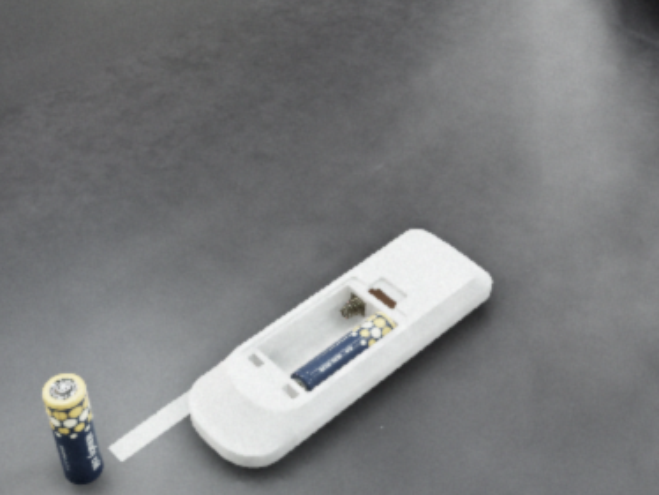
Measure how far the white strip @ (x=143, y=430) and the battery @ (x=76, y=464) are from each other. Use millimetres. Answer in a sentence.
Answer: The 3D distance between the white strip @ (x=143, y=430) and the battery @ (x=76, y=464) comes to 35 mm.
Depth estimate for the white strip @ (x=143, y=430), please. Use millimetres. Answer in a sentence.
Answer: In this image, the depth of the white strip @ (x=143, y=430) is roughly 380 mm.
what is distance of the battery @ (x=76, y=464) to the camera
Use millimetres. Answer in a sentence.
Answer: From the viewpoint of this photo, the battery @ (x=76, y=464) is 352 mm away.
Camera distance of the white remote controller @ (x=429, y=298)? Use millimetres. Tell me briefly.
Answer: The white remote controller @ (x=429, y=298) sits 408 mm from the camera.
Which is nearer to us in this shot, the spot at (x=140, y=34) or the spot at (x=166, y=328)? Answer in a sentence.
Answer: Of the spot at (x=140, y=34) and the spot at (x=166, y=328), the shallower in depth is the spot at (x=166, y=328).
In terms of distance from the camera, by what margin does the spot at (x=631, y=214) exceed the spot at (x=393, y=282)? Use millimetres. Answer in a sentence.
Answer: With the spot at (x=393, y=282) set to zero depth, the spot at (x=631, y=214) sits at 67 mm.
Pick the farther one: the spot at (x=651, y=393) or the spot at (x=404, y=214). Answer in a sentence.
Answer: For the spot at (x=651, y=393) versus the spot at (x=404, y=214), the deeper object is the spot at (x=404, y=214).
Depth to the spot at (x=272, y=140), please. Use millimetres. Answer in a sentence.
Answer: The range from the camera to the spot at (x=272, y=140) is 515 mm.
